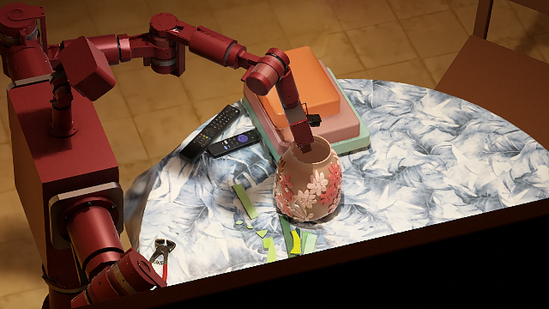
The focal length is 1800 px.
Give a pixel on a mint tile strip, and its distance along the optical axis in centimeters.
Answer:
(312, 237), 434.0 centimeters

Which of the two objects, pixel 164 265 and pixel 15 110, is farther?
pixel 164 265

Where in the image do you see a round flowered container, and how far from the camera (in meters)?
[307,195], 4.300 meters

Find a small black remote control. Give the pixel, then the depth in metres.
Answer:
(250, 138), 4.545 metres

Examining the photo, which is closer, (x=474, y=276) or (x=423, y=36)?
(x=474, y=276)

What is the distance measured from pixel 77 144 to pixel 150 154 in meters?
1.81

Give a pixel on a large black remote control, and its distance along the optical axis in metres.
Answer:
[202,139], 4.535 metres

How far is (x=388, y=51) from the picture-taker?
592.9 cm

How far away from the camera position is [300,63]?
4556mm

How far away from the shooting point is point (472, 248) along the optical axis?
266.9 cm

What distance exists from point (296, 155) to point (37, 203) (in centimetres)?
84.8

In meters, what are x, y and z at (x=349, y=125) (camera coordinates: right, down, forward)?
(0.187, -0.072, 4.486)

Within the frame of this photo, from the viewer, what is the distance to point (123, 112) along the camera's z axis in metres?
5.67

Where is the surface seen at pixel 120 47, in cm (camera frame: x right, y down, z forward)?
(-35.4, -24.6, 414.0)

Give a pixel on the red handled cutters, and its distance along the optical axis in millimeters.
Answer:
(161, 251), 4284 millimeters

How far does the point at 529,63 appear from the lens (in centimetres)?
525.1

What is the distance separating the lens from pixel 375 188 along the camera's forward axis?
4477 mm

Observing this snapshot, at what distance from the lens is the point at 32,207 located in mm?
3865

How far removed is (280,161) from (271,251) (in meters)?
0.22

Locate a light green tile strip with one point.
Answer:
[253,214]

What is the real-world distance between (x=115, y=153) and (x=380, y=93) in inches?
45.09

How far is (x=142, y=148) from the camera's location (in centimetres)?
556.7

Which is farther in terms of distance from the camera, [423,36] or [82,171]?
[423,36]
